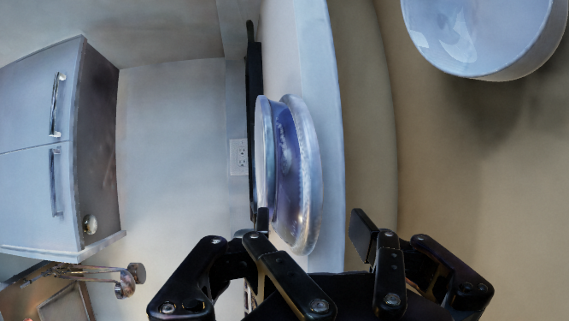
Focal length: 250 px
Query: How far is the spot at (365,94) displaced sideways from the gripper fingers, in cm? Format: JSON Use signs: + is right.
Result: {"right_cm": 11.7}
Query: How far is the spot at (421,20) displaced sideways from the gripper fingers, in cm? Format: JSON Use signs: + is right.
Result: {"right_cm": 13.2}
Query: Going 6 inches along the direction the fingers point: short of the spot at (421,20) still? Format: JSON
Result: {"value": false}
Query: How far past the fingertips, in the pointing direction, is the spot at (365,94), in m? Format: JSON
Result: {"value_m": 0.206}
